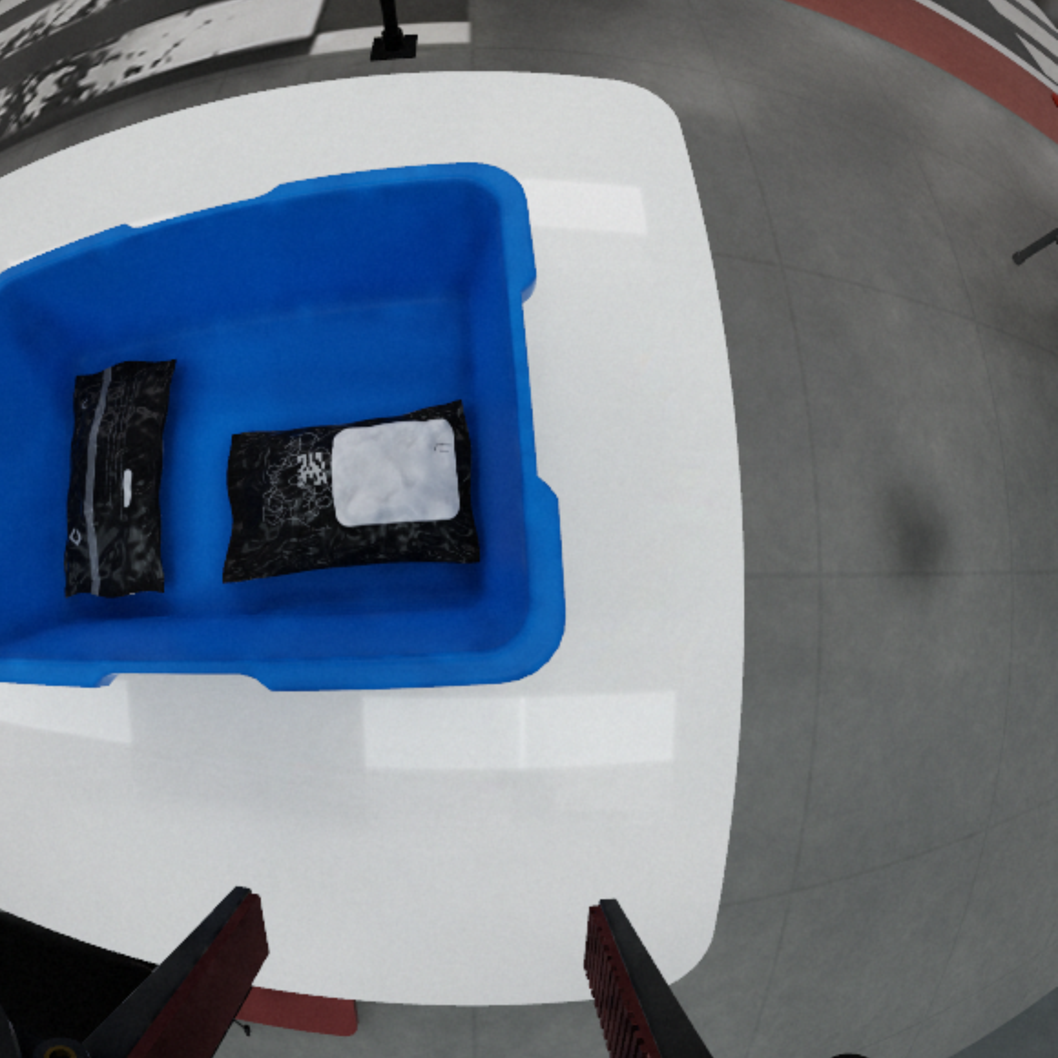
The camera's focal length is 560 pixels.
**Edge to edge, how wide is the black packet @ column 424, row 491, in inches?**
About 3 inches, judging by the image.

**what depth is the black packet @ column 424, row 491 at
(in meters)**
0.27 meters from the camera.

